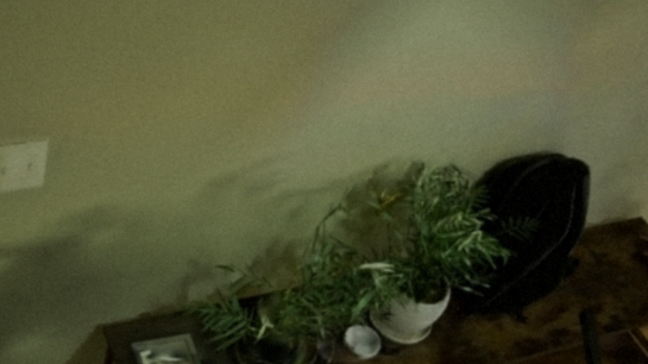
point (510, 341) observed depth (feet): 8.1
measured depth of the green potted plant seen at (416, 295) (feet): 7.2
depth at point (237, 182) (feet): 6.5
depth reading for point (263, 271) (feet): 7.5
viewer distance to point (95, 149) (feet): 5.6
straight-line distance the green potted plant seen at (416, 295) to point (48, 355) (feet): 2.9
